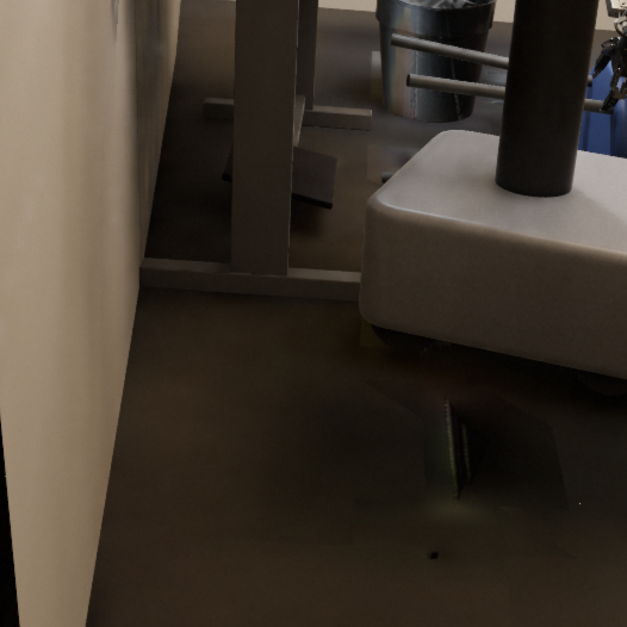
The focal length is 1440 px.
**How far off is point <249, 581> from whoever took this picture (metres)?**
1.79 meters

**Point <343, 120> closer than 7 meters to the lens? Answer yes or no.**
yes

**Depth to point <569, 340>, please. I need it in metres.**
2.23 meters

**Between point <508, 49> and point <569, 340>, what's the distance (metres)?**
2.22 meters

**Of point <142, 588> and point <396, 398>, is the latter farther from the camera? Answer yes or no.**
yes

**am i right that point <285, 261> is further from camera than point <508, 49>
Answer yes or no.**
no

